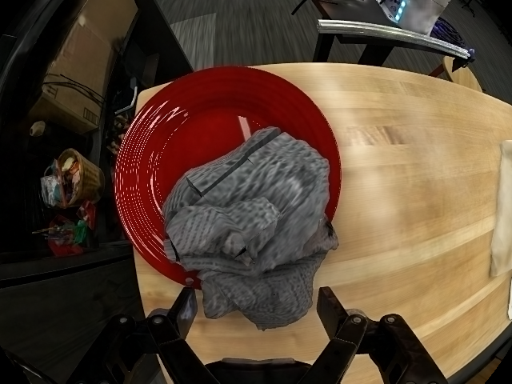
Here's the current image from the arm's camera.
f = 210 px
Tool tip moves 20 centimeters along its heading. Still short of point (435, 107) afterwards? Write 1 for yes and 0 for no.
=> 0
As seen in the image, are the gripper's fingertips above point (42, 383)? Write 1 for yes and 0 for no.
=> 1.
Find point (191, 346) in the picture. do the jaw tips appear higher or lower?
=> The jaw tips are higher in the picture.
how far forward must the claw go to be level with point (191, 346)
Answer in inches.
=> Approximately 2.1 inches.
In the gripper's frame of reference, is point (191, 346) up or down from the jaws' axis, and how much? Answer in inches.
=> Move 5.1 inches down.
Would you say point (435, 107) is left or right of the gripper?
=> right
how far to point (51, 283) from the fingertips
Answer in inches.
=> 17.1 inches in a straight line.
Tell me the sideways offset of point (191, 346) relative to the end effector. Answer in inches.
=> Approximately 3.3 inches to the left.
